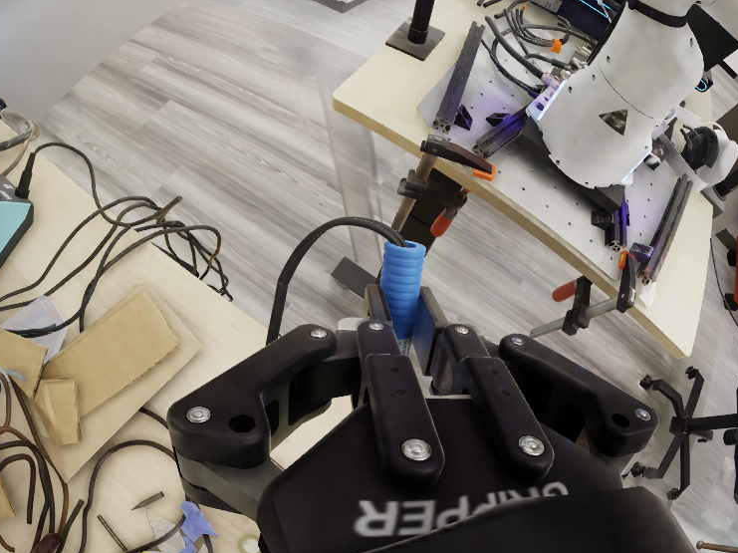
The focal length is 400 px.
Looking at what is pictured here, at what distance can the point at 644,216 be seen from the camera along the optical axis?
54.4cm

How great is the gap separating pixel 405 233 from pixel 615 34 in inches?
22.53

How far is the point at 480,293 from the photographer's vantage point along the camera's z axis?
1465 mm

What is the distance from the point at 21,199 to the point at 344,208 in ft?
3.936

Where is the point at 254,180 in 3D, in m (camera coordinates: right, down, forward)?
(-0.440, -0.376, 1.502)

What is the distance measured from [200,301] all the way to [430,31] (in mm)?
571

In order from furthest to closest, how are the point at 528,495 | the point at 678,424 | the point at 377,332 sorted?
the point at 678,424, the point at 377,332, the point at 528,495

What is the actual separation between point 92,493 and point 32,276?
0.889 feet

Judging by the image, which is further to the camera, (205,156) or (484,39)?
(205,156)

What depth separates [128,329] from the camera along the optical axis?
346mm

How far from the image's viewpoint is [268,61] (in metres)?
1.746

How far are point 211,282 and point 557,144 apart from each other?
3.920 ft

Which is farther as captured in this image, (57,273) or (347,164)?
(347,164)

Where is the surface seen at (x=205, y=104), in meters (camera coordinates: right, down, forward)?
(-0.719, -0.790, 1.613)

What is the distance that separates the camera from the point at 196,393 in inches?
3.32

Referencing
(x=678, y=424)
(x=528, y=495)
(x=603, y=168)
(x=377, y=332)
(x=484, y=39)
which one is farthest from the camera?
(x=678, y=424)

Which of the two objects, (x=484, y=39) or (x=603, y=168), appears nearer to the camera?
(x=603, y=168)

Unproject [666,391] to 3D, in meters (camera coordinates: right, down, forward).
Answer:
(1.239, 0.445, 1.312)

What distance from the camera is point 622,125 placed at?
386 millimetres

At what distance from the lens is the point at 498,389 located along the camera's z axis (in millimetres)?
93

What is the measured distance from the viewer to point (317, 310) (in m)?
1.362

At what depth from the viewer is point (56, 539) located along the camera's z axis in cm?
26.1

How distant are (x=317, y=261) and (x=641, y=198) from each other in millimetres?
1076
